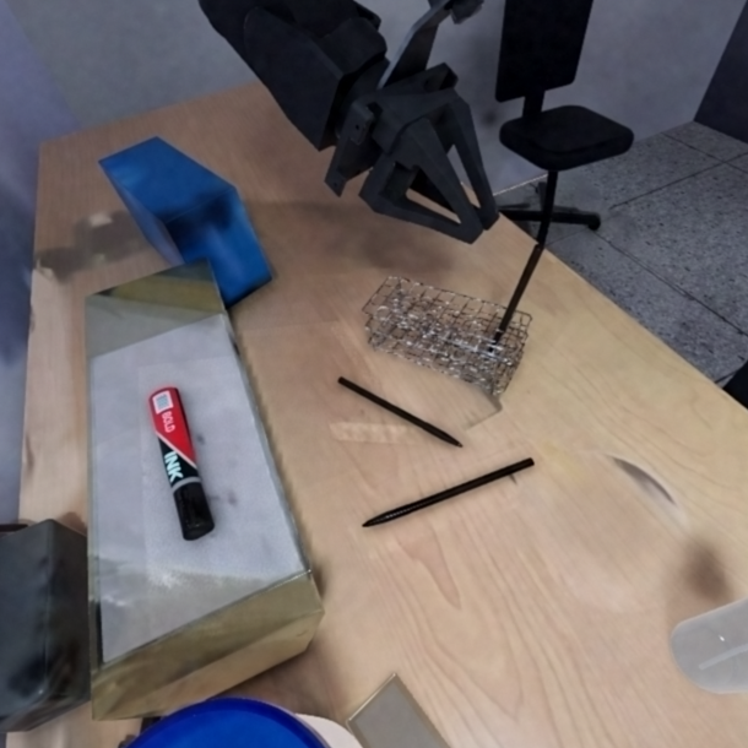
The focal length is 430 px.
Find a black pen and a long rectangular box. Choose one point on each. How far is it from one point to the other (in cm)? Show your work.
Black pen: pixel (370, 522), depth ≈ 35.3 cm
Long rectangular box: pixel (167, 597), depth ≈ 26.1 cm
Difference in the image plane ≈ 12.2 cm
Depth difference = 35.3 - 26.1 = 9.2 cm
Straight-line distance = √(difference in the image plane² + depth difference²) = √(12.2² + 9.2²) = 15.3 cm
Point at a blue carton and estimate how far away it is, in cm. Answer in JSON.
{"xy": [178, 189], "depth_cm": 47.4}
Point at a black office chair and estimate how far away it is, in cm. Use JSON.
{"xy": [569, 131], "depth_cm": 171.0}
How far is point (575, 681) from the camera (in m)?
0.283
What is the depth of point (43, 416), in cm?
46.5
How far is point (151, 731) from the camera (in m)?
0.170
